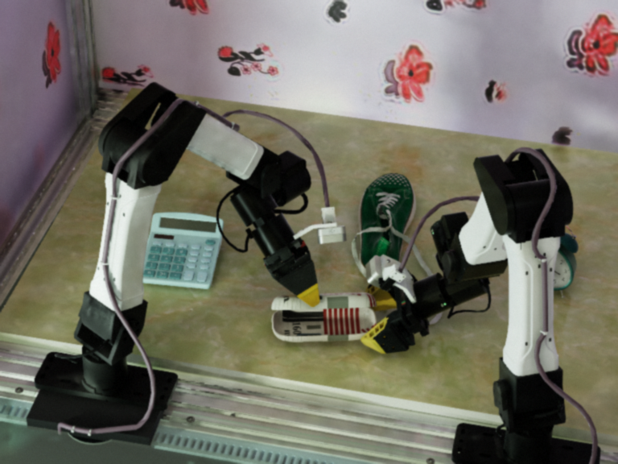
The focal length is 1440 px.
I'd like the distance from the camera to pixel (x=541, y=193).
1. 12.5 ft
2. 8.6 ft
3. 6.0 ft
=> 3.
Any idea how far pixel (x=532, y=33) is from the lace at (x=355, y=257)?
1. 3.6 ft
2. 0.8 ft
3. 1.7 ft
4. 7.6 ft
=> 3.
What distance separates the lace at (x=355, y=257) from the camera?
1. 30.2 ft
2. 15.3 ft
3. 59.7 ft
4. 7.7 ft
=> 4.
